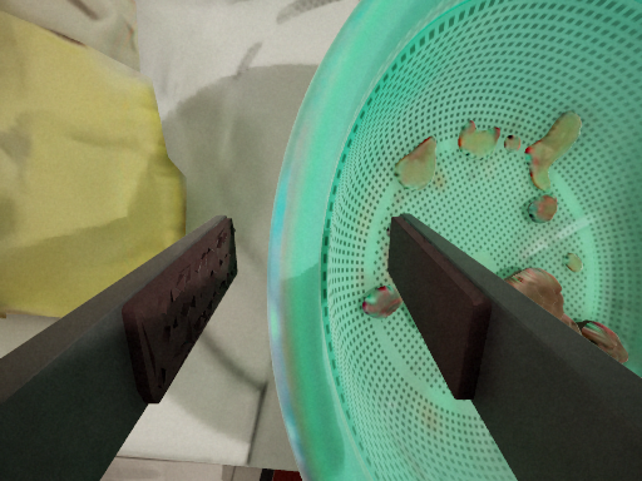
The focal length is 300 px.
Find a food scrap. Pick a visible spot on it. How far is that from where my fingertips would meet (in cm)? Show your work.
Where the fingertips would meet: at (313, 245), depth ≈ 9.9 cm
Food scrap: at (541, 214), depth ≈ 20.9 cm
Forward = object depth − fingertip depth = 20.9 − 9.9 = 11.0 cm
Right of the fingertips ≈ 15.6 cm
Down from the fingertips ≈ -1.9 cm
Straight-line distance = √(forward² + right² + down²) = √(11.0² + 15.6² + (-1.9)²) = 19.2 cm
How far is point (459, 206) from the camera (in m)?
0.203
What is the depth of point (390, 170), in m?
0.179
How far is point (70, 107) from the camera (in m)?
0.174
